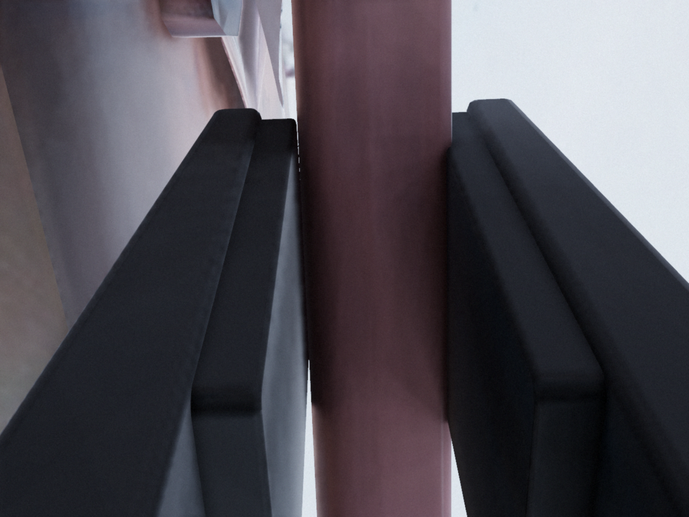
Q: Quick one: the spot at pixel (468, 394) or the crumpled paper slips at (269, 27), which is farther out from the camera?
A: the crumpled paper slips at (269, 27)
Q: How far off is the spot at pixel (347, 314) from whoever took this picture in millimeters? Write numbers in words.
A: sixty-five millimetres
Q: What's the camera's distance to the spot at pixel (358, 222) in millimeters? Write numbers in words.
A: sixty-three millimetres
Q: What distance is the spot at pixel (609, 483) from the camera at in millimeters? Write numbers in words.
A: thirty-five millimetres
